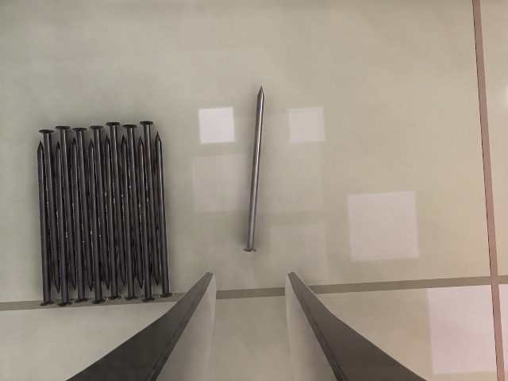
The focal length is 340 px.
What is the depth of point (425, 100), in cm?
15.5
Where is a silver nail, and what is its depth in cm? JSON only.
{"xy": [257, 128], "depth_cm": 15.2}
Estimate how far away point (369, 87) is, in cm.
15.5
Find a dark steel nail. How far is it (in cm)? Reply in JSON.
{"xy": [158, 144], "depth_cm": 15.4}
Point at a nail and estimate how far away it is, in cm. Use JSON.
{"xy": [116, 171], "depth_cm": 15.3}
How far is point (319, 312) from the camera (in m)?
0.081
